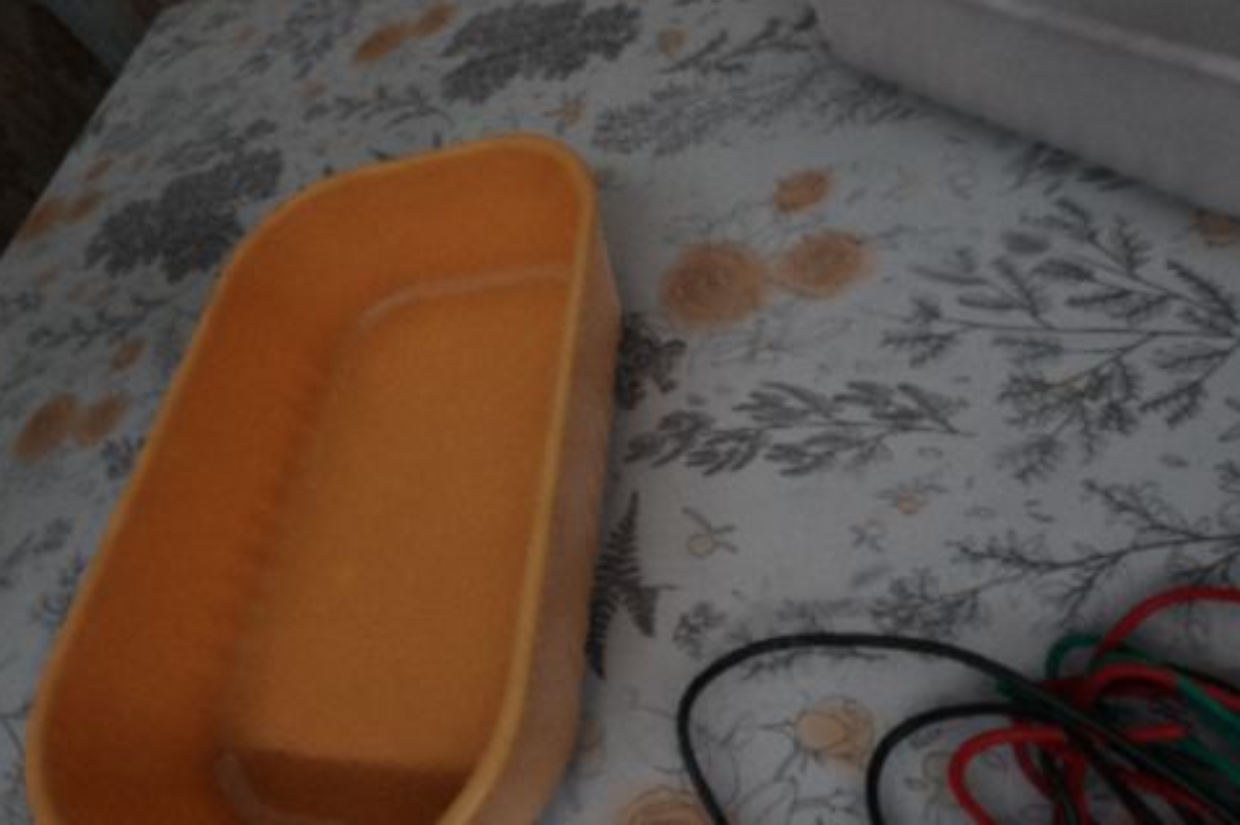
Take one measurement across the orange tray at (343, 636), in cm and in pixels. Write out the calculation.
Physical span ≈ 16.5 cm
Edge pixels: (134, 462), (601, 513)
Span in the image = √((601 - 134)² + (513 - 462)²) = 470 px
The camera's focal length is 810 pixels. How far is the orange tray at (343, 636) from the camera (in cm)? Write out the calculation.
Depth = focal length · physical span / span in the image = 810 · 16.5 / 470 = 28.4 cm
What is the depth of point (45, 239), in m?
0.559
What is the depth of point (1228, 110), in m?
0.215
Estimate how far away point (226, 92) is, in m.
0.577
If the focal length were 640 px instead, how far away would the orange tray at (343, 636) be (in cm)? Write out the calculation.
Depth = focal length · physical span / span in the image = 640 · 16.5 / 470 = 22.5 cm
